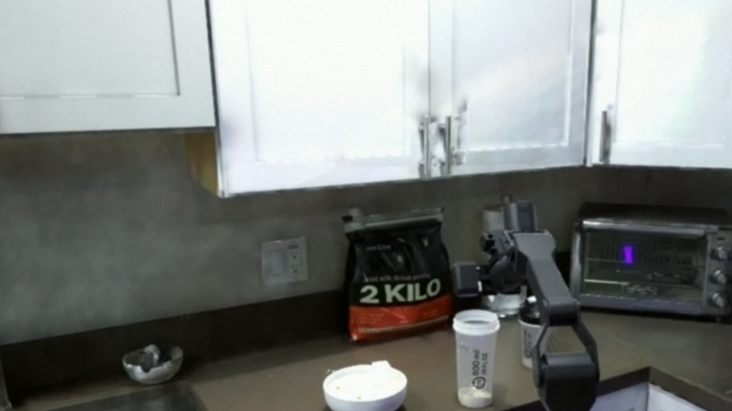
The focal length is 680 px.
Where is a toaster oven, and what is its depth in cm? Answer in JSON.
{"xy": [634, 264], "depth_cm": 188.9}
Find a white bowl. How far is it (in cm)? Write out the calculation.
Position in the image: (355, 408)
Edges: (324, 392), (405, 392)
Apparent size = 405 - 324 = 81 px
Actual size ≈ 15.7 cm
Depth = focal length × actual size / apparent size = 680 × 15.7 / 81 = 131.8 cm
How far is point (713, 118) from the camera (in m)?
1.675
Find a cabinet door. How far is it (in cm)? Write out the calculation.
Position in the image: (299, 75)
Edges: (212, 44), (428, 42)
Apparent size = √((428 - 212)² + (44 - 42)²) = 216 px
Actual size ≈ 45.0 cm
Depth = focal length × actual size / apparent size = 680 × 45.0 / 216 = 141.7 cm
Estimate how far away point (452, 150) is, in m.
1.560
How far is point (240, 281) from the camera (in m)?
1.704
